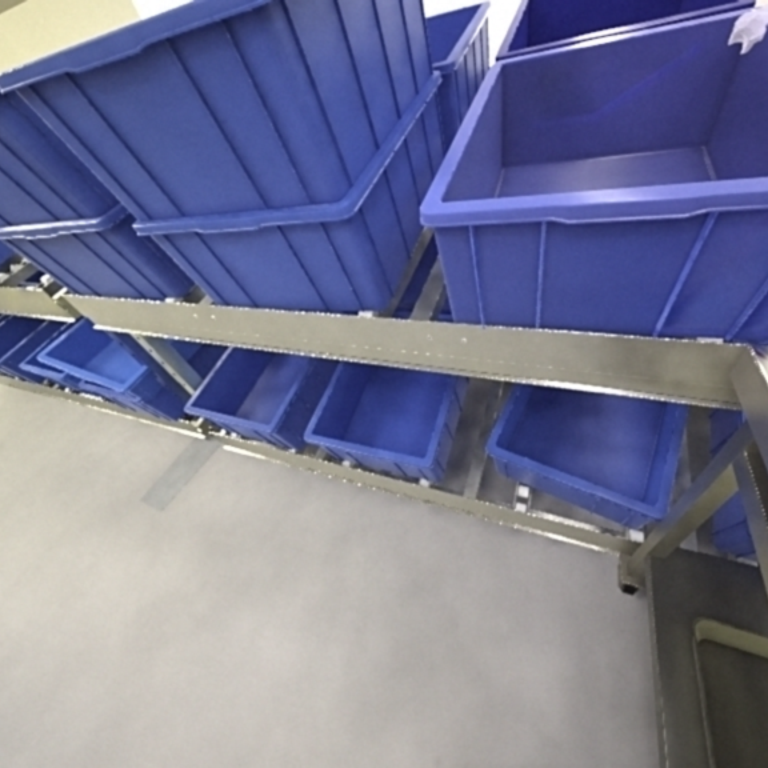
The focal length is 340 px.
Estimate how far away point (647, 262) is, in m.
0.320
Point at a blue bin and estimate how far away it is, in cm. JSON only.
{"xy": [188, 111], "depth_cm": 34.3}
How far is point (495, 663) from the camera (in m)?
0.768
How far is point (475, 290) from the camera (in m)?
0.403
